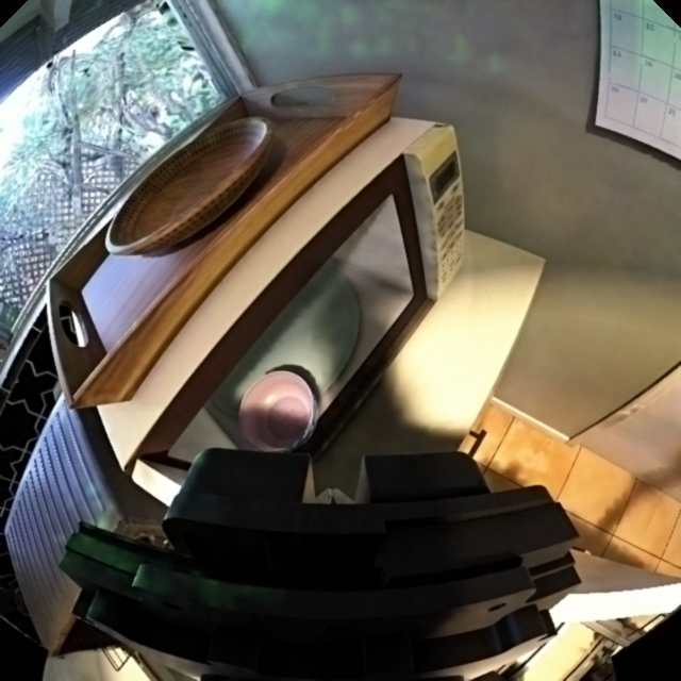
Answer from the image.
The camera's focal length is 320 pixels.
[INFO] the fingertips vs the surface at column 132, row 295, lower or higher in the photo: lower
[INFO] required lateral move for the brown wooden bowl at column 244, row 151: left
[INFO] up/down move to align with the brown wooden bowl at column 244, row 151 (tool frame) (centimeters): up 22.3
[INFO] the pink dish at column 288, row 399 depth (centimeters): 45.9
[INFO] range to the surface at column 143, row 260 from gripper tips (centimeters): 37.8
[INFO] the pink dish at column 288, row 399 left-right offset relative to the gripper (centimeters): left 6.8
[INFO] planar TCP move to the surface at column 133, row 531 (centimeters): left 22.7 and down 16.8
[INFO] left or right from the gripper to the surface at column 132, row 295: left
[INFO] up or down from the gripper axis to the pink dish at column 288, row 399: down
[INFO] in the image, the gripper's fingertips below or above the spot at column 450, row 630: above
